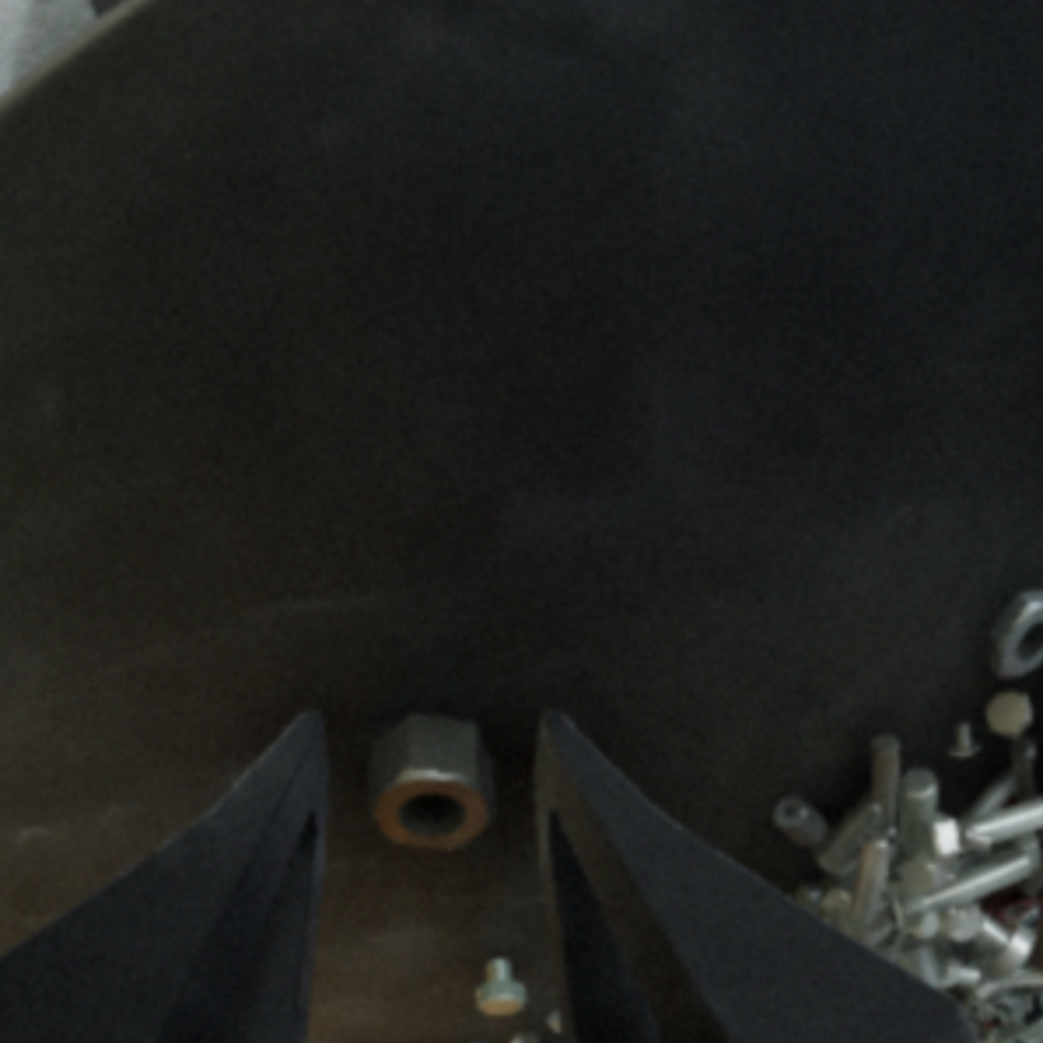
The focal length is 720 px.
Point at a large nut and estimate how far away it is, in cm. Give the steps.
Location: (428, 750)
Edge pixels: (368, 780), (493, 780)
Size in pixels = 493 - 368 = 125 px
Actual size ≈ 1.8 cm
Depth = focal length · actual size / size in pixels = 720 · 1.8 / 125 = 10.4 cm
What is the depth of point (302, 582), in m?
0.097
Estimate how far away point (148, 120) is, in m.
0.071
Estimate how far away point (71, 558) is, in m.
0.095
